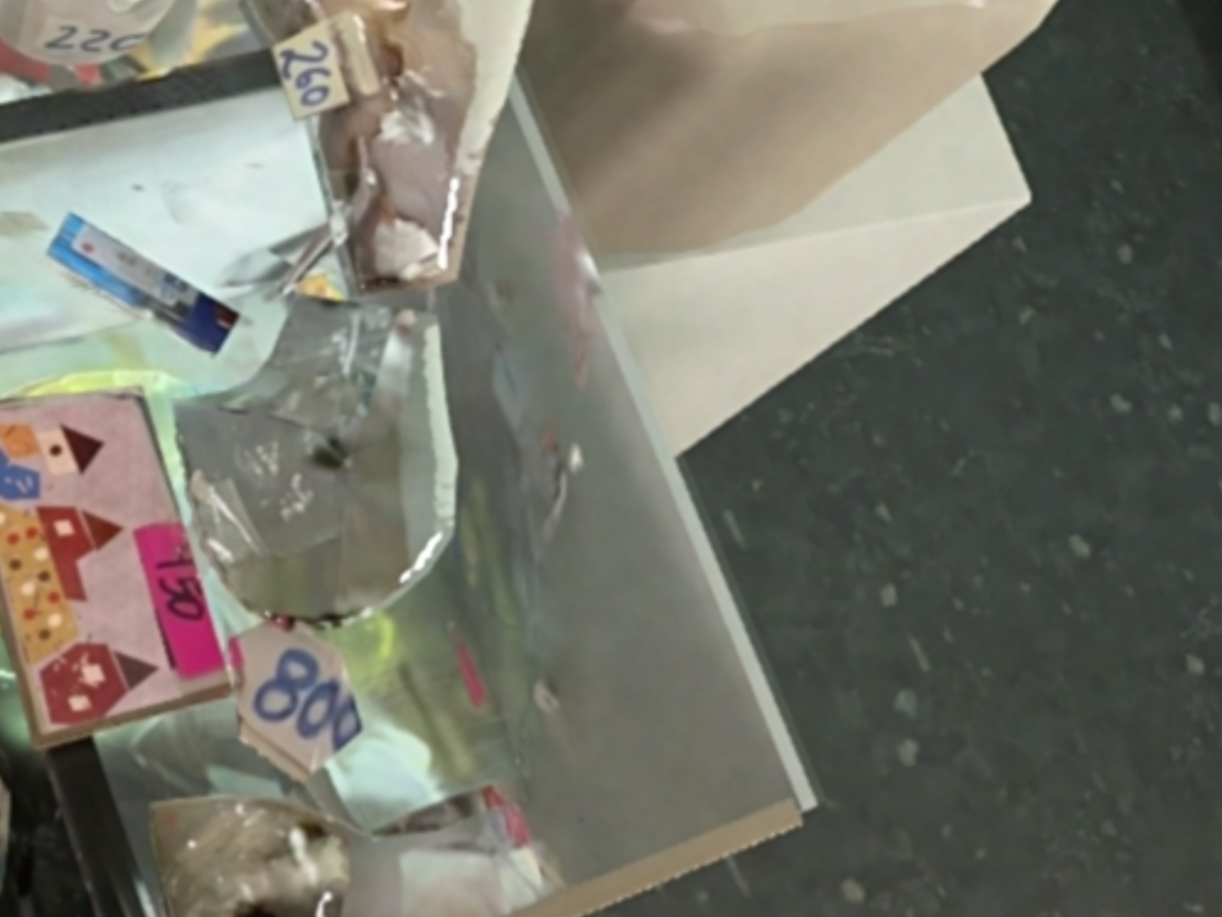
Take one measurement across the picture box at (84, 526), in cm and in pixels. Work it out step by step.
Real size ≈ 12.5 cm
Edge pixels: (51, 393), (133, 722)
Apparent size = sqrt((133 - 51)^2 + (722 - 393)^2) = 339 px
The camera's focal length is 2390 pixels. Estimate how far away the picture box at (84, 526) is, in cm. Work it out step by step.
Depth = focal length * real size / apparent size = 2390 * 12.5 / 339 = 88.1 cm
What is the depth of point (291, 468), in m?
0.900
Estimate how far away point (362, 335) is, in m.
0.947
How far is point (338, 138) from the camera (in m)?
0.971
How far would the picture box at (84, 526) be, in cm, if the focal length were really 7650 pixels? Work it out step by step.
Depth = focal length * real size / apparent size = 7650 * 12.5 / 339 = 282.1 cm
